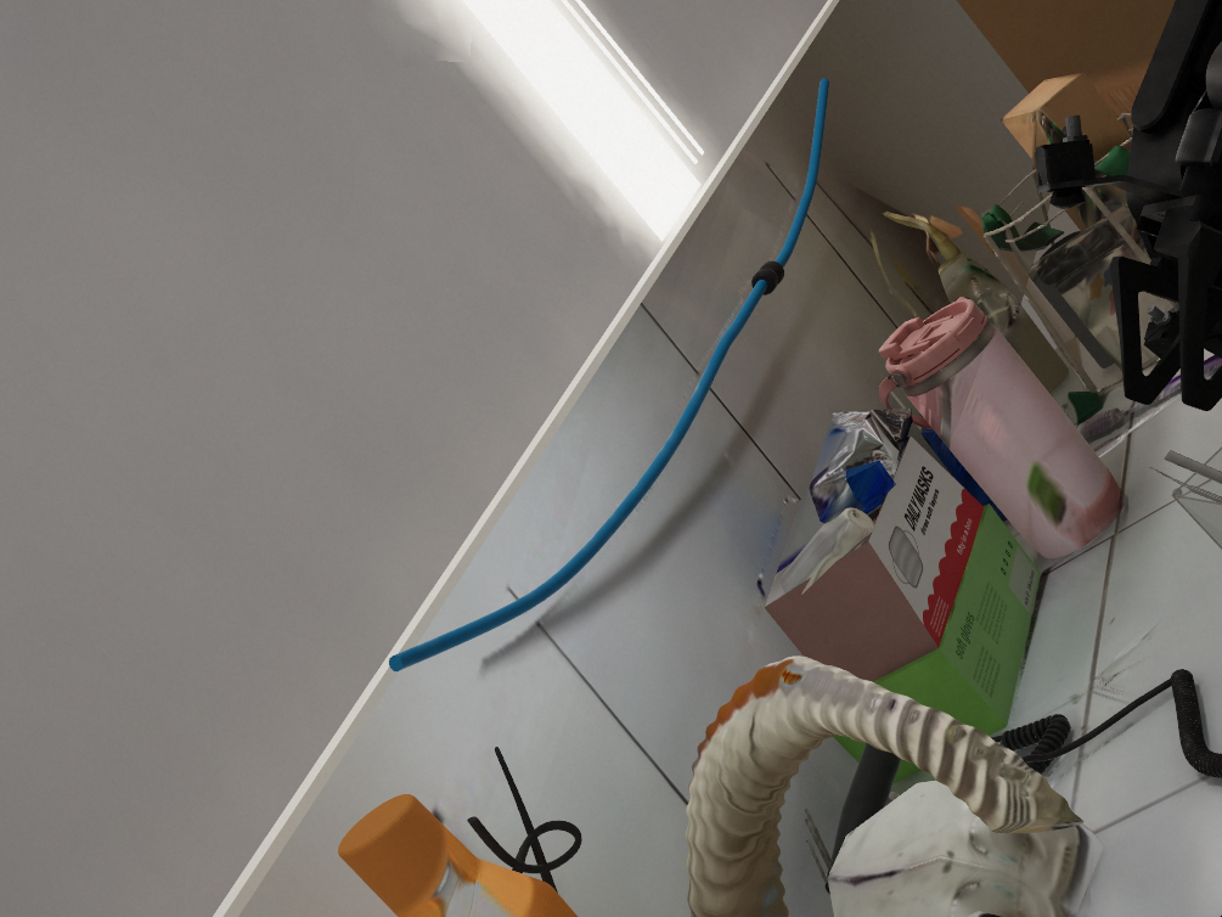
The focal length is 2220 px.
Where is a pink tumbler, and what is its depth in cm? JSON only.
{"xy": [1065, 479], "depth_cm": 179.9}
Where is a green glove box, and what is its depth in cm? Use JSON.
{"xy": [984, 617], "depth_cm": 170.7}
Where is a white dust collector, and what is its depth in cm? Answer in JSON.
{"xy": [997, 787], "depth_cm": 116.6}
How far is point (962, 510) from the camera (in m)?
1.781
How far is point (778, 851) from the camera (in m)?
1.290
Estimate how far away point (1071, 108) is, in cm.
201.9
